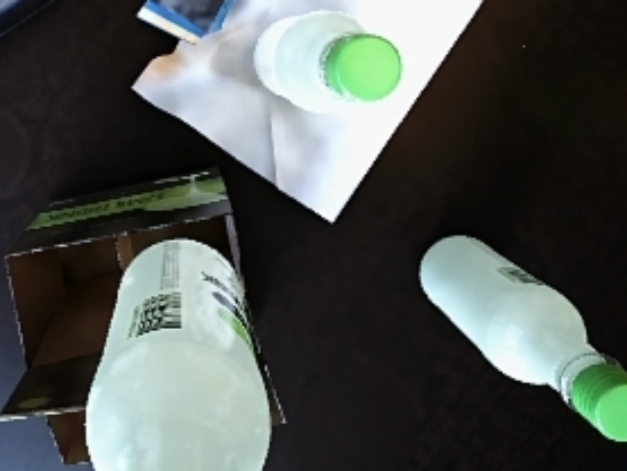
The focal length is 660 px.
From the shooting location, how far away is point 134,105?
391 millimetres

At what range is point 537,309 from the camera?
0.358 metres

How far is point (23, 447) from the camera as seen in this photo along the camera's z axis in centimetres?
44.2

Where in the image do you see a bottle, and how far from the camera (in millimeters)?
(164,386), 162 millimeters

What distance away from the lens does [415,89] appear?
422mm

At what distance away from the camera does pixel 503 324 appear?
14.19 inches

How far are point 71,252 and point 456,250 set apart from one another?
238 mm

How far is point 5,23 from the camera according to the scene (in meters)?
0.344

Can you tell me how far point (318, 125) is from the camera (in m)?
0.412

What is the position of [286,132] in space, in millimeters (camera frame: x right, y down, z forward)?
(-19, -65, 407)

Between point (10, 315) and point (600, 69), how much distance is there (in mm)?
406

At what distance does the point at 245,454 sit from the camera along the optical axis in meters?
0.168

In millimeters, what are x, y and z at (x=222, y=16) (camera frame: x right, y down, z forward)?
(-54, -131, 377)

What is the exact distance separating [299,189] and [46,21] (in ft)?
0.617
